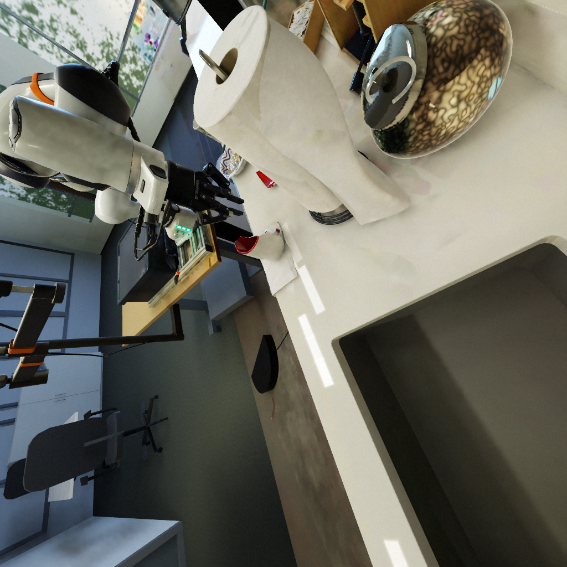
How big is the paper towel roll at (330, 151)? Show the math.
True size: about 37.5 cm
Endpoints: (211, 50), (401, 211)
Size in pixels = sqrt((401 - 211)^2 + (211 - 50)^2) = 249 px
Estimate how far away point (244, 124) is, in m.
0.27
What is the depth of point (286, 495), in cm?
146.4
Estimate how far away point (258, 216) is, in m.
0.70
